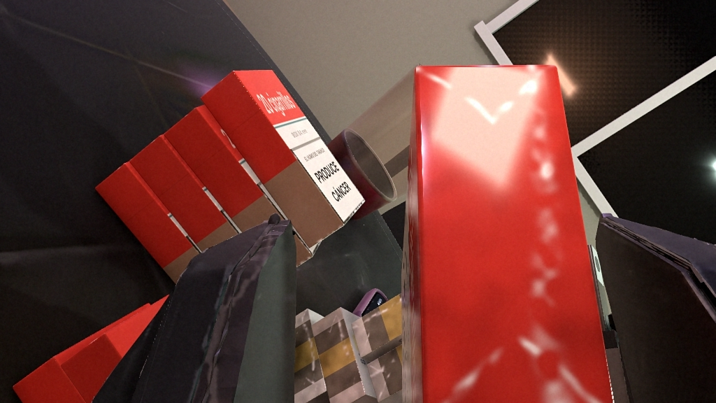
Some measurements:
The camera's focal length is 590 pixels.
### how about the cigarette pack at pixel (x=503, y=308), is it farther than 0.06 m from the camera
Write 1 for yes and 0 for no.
1

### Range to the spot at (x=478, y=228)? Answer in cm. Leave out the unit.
8.1

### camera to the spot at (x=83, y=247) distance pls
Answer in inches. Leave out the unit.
10.5

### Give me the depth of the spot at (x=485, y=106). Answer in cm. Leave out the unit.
9.0

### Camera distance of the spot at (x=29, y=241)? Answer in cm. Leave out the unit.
24.4

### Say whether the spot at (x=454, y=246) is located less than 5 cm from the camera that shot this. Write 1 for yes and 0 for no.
0

